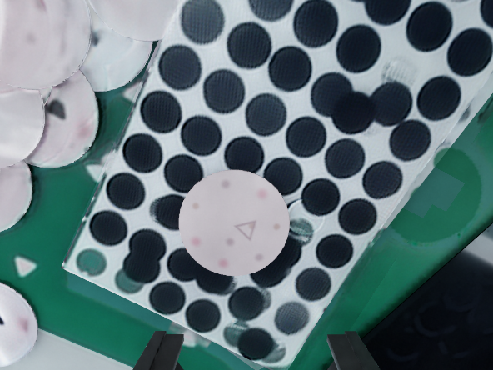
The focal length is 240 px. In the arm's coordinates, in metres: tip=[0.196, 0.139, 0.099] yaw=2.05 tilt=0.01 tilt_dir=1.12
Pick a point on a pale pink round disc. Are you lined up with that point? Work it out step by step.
Pale pink round disc: at (243, 224)
Where the gripper would land: (254, 321)
Offset right in the picture ≈ -0.005 m
Offset up in the picture ≈ 0.052 m
Picture right, in the arm's axes = (cos(yaw), sin(yaw)) = (cos(2.05), sin(2.05)) = (-0.461, 0.887)
Picture up, in the arm's axes = (-sin(yaw), cos(yaw)) = (-0.887, -0.461)
Move = offset right · picture right + offset up · picture up = -0.005 · (-0.461, 0.887) + 0.052 · (-0.887, -0.461) = (-0.044, -0.028) m
Target = tip + move = (0.196, 0.139) + (-0.044, -0.028) = (0.152, 0.111) m
Length of the move = √((-0.044)² + (-0.028)²) = 0.052 m
Lined up (within 0.02 m)? 0.052 ≥ 0.02, so no
